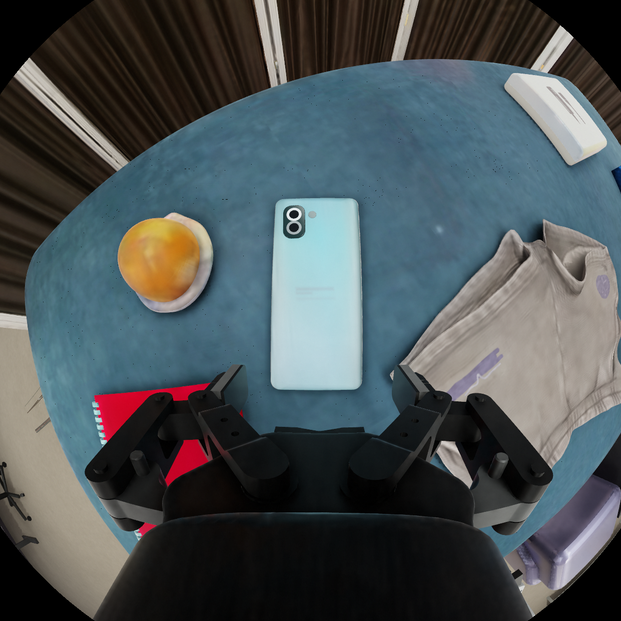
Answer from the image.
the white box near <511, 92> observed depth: 22.9 centimeters
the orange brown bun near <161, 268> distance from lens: 17.3 centimeters
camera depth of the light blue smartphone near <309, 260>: 20.7 centimeters
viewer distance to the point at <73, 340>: 21.8 centimeters
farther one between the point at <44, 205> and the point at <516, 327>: The point at <44, 205>
